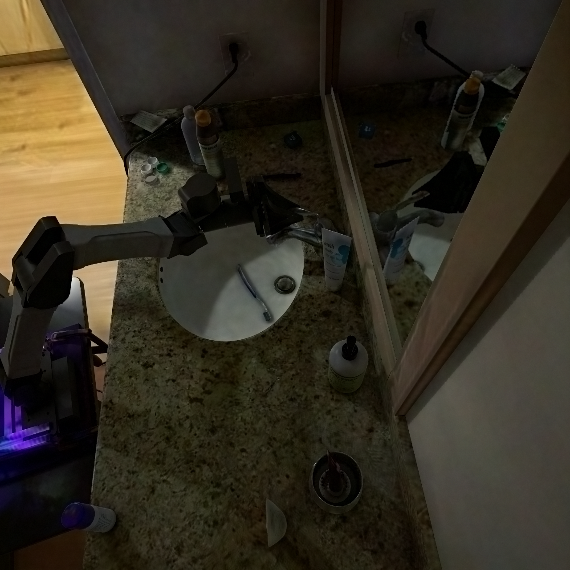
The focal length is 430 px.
Q1. Can you tell how much farther the camera is from the sun spray near column 209, row 152 than from pixel column 381, row 185?
A1. around 372 mm

Q2. Can you tell how much farther the camera is from pixel column 89, row 0 than from the pump bottle near column 352, row 353?
A2. around 211 mm

Q3. Can you tell how much farther the camera is from pixel column 369, row 425 than from pixel column 561, row 211?
A3. around 535 mm

Q4. Guess how far pixel column 385, row 421 is from the lens.
A4. around 801 mm

Q5. Pixel column 211, row 181 — depth?
A5. around 782 mm

Q6. Quick one: depth of pixel column 50, row 504?
A6. around 872 mm

